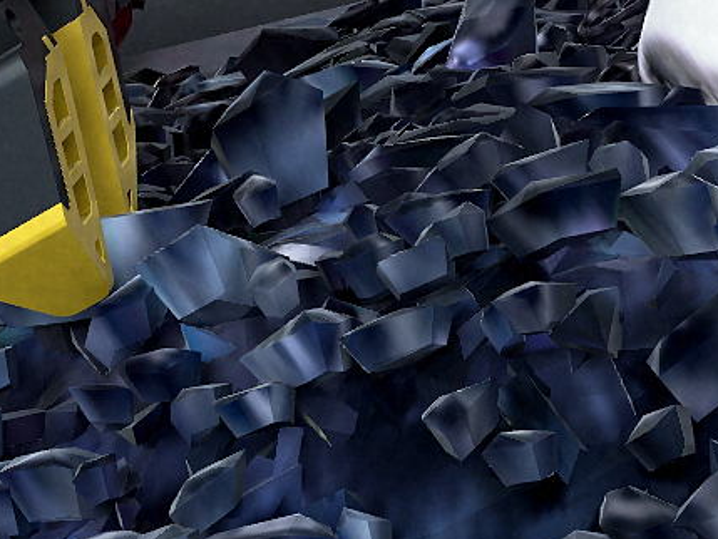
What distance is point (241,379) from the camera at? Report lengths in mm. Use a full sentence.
Along the camera's viewing axis, point (241,379) is 543 mm out.

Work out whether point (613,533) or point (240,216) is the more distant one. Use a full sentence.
Of point (613,533) and point (240,216), the one farther from the camera is point (240,216).

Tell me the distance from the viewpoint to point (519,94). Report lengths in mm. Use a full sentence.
The image puts point (519,94) at a depth of 609 mm.

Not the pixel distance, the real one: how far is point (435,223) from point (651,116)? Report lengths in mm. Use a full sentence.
Point (435,223) and point (651,116) sit about 85 mm from each other.

